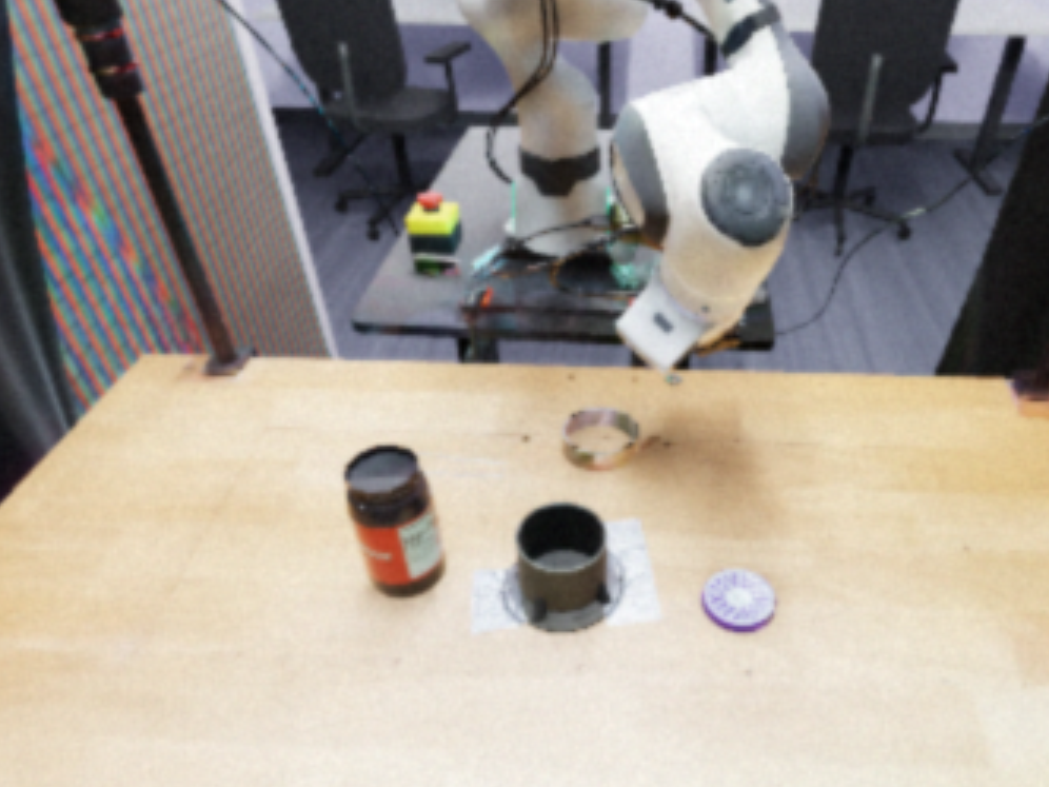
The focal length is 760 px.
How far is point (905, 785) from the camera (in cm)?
55.6
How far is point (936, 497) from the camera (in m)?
0.791
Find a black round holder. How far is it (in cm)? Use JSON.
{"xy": [570, 576], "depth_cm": 63.0}
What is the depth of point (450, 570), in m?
0.710
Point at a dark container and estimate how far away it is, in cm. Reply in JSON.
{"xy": [402, 554], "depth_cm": 64.1}
